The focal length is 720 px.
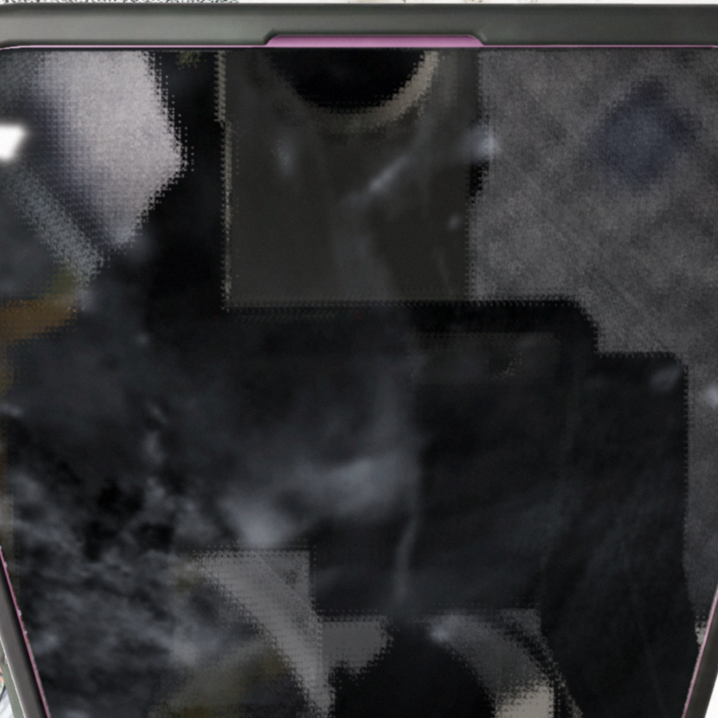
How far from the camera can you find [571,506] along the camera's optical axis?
6.6cm

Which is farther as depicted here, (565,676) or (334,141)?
(565,676)

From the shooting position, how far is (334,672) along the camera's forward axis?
7.4 centimetres

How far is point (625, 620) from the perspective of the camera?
7.2 centimetres

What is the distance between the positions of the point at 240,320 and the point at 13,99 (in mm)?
22

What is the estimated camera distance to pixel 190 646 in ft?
0.236

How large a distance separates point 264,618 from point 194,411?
24 mm

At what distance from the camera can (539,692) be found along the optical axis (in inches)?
2.99

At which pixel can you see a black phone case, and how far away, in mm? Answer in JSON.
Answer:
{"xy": [203, 27], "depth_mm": 48}

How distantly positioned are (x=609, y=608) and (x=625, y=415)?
2.2 centimetres

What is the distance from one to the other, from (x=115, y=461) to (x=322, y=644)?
0.028 meters

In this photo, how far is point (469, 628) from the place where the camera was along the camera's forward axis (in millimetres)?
72

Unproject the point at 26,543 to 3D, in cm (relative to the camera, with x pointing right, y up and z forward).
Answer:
(-3.0, -1.7, 6.6)

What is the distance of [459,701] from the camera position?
0.250 feet

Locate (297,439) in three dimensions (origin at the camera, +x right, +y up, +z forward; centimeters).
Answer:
(-0.5, -0.7, 6.2)

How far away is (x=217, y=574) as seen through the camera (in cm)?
6.8

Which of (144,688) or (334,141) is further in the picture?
(144,688)
